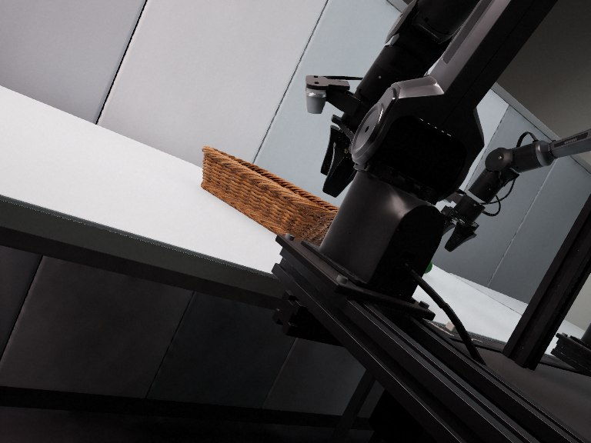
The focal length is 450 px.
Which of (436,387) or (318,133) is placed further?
(318,133)

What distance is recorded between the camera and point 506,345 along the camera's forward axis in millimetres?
547

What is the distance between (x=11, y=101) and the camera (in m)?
0.772

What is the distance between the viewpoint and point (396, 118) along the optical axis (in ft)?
1.240

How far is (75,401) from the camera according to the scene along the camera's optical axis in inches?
47.78

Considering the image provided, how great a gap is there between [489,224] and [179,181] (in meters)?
1.385

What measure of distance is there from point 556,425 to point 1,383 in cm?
123.7

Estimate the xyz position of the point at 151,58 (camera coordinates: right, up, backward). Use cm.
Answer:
(-32.5, 37.0, -102.0)

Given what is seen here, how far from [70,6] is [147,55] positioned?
0.171m

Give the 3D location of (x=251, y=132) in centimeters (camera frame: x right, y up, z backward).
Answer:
(-11.7, 23.5, -118.8)

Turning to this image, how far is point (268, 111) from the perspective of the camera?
3.907ft

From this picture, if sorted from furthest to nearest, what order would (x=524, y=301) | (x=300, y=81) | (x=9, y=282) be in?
1. (x=524, y=301)
2. (x=300, y=81)
3. (x=9, y=282)

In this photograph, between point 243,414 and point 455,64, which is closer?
point 455,64

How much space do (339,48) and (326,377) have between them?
1.114 meters

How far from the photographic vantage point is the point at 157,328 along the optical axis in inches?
49.29

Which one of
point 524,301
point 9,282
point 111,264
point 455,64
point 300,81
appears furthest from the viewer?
point 524,301

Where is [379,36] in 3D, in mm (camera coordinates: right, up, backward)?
(237, 522, -1269)

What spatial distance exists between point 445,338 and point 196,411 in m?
1.231

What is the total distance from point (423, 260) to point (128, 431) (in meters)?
1.163

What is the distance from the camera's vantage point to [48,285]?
1.081 m

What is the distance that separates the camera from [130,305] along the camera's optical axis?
1194 millimetres

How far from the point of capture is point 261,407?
154.1 cm

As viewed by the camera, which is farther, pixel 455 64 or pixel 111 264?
pixel 111 264
